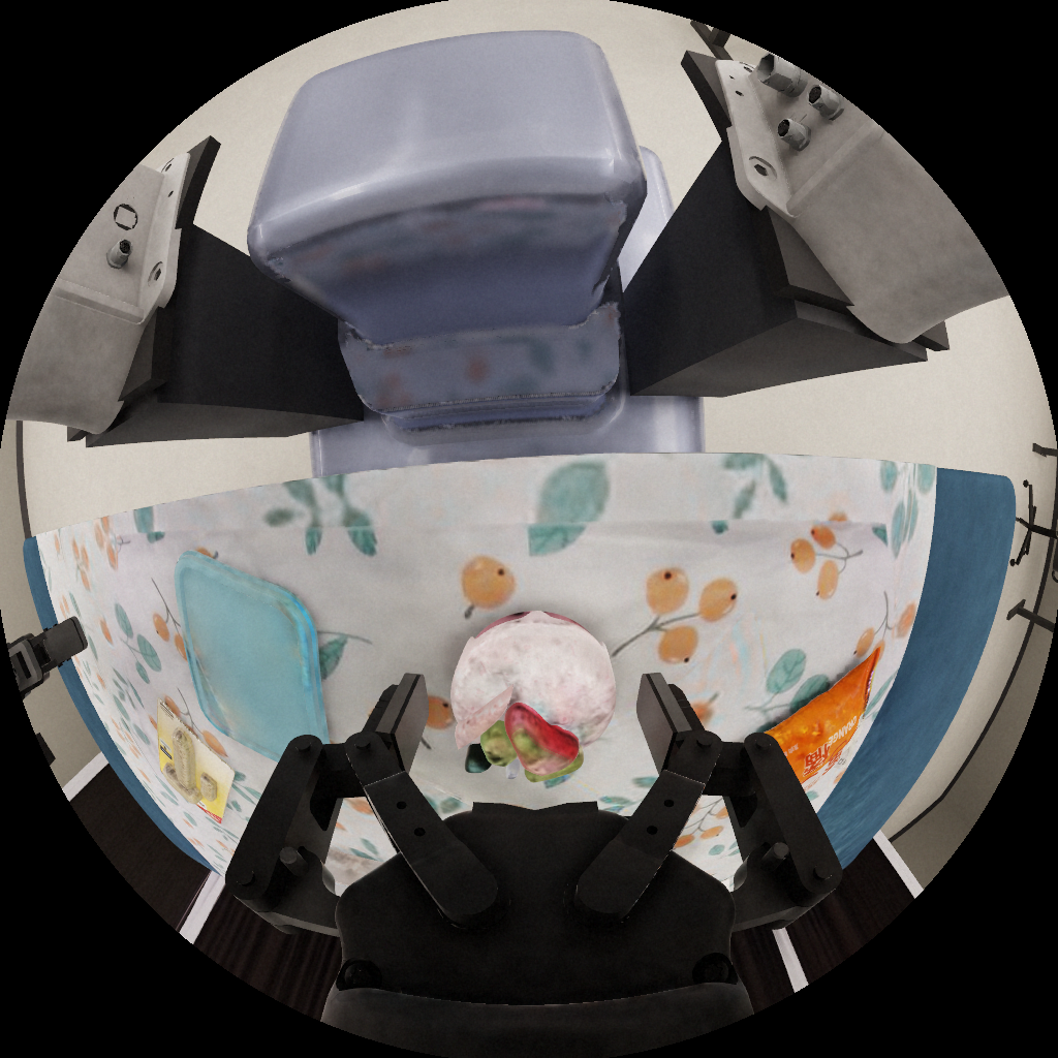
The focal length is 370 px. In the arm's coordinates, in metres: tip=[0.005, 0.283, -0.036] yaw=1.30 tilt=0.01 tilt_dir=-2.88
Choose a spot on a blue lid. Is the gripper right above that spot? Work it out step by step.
Blue lid: at (259, 625)
Where the gripper would land: (532, 677)
Gap right in the picture ≈ -0.145 m
Gap up in the picture ≈ 0.010 m
Picture right, in the arm's axes = (cos(yaw), sin(yaw)) = (cos(1.30), sin(1.30)) = (0.267, 0.964)
Picture up, in the arm's axes = (-sin(yaw), cos(yaw)) = (-0.964, 0.267)
Move = gap right × picture right + gap up × picture up = -0.145 × (0.267, 0.964) + 0.010 × (-0.964, 0.267) = (-0.048, -0.137) m
New position = tip + move = (0.005, 0.283) + (-0.048, -0.137) = (-0.043, 0.146) m
Length of the move = √((-0.048)² + (-0.137)²) = 0.145 m
Lined up (within 0.02 m)? 0.145 ≥ 0.02, so no
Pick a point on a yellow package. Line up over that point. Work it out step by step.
Yellow package: at (211, 790)
Where the gripper would land: (532, 677)
Gap right in the picture ≈ -0.304 m
Gap up in the picture ≈ -0.190 m
Picture right, in the arm's axes = (cos(yaw), sin(yaw)) = (cos(1.30), sin(1.30)) = (0.267, 0.964)
Picture up, in the arm's axes = (-sin(yaw), cos(yaw)) = (-0.964, 0.267)
Move = gap right × picture right + gap up × picture up = -0.304 × (0.267, 0.964) + (-0.190) × (-0.964, 0.267) = (0.102, -0.344) m
New position = tip + move = (0.005, 0.283) + (0.102, -0.344) = (0.107, -0.061) m
Length of the move = √(0.102² + (-0.344)²) = 0.359 m
Already lined up (within 0.02 m)? 0.359 ≥ 0.02, so no
